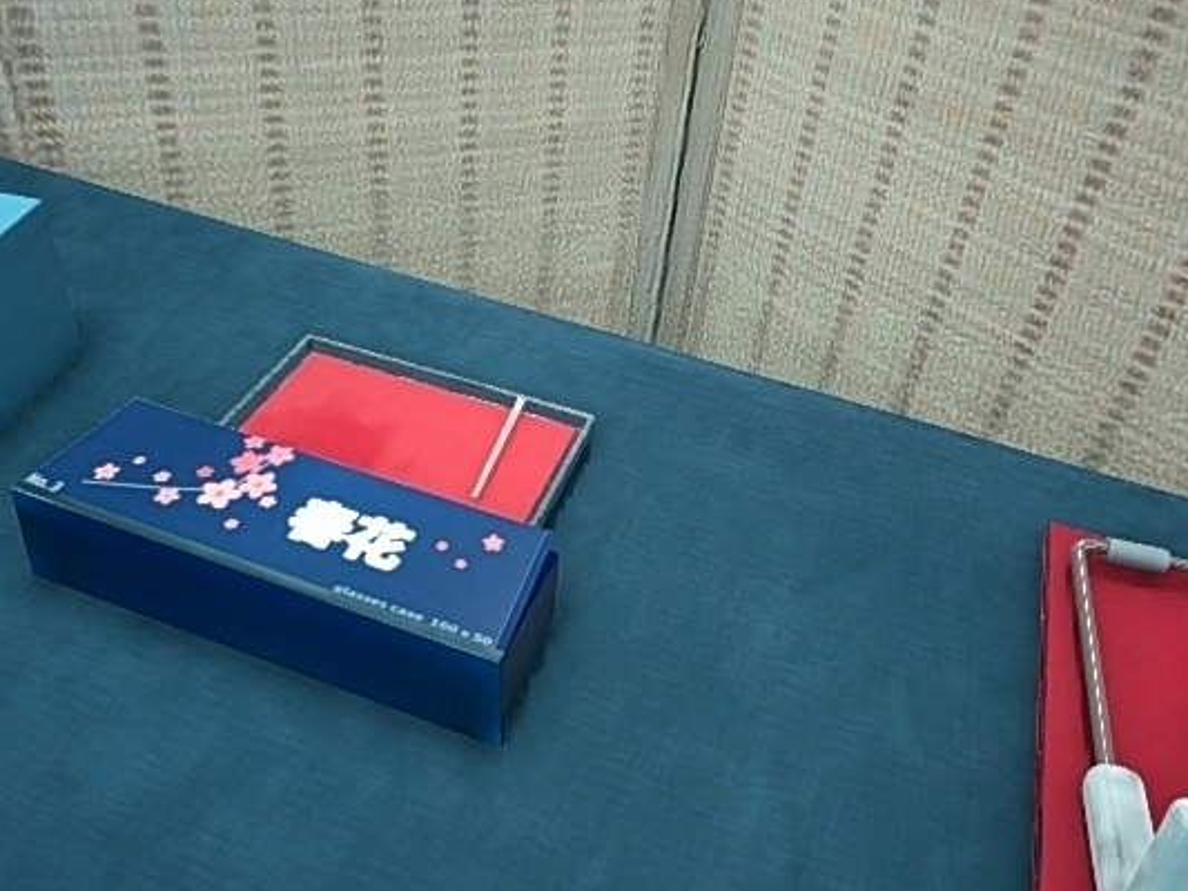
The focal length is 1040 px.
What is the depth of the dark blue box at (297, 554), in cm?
32.8
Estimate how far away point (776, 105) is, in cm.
73.5
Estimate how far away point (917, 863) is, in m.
0.288
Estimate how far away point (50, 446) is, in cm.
38.5
